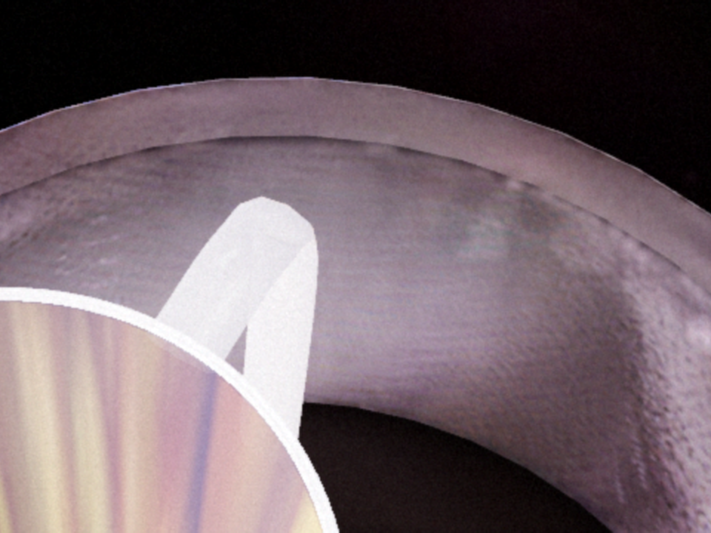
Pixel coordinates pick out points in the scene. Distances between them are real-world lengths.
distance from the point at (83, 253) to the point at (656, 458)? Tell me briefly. Around 6.3 inches.
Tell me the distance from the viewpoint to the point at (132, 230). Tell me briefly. Estimated at 24.7 inches.
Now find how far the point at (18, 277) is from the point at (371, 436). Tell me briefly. Around 5.7 inches.
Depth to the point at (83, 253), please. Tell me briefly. Depth: 24.8 inches.
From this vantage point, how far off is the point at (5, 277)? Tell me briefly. I'd say 24.5 inches.
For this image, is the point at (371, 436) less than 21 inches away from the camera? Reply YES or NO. NO
